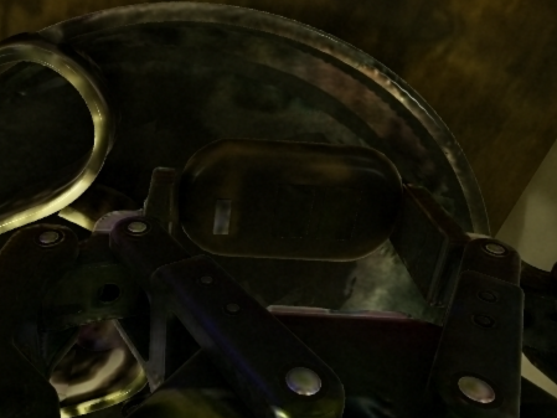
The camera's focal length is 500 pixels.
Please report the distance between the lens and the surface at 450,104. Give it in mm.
259 millimetres.
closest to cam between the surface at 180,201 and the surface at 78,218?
The surface at 180,201.
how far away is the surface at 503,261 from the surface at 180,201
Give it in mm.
89 millimetres.
